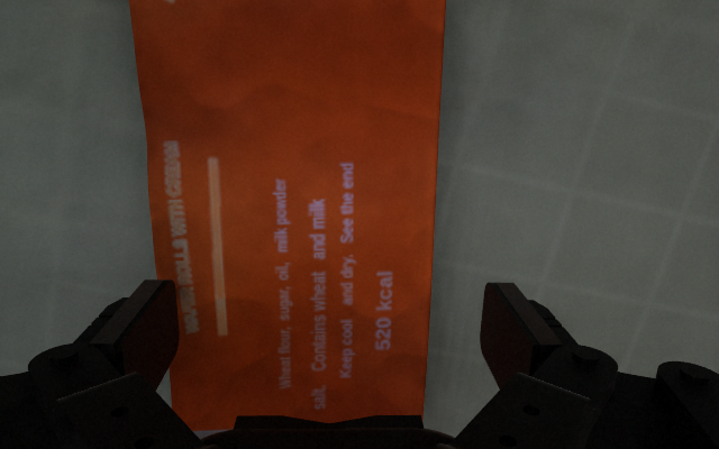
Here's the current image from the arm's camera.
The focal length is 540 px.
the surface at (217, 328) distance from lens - 0.16 m
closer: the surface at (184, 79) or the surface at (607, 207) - the surface at (184, 79)
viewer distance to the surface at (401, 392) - 0.17 m
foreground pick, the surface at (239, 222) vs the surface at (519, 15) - the surface at (239, 222)
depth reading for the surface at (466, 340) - 0.22 m
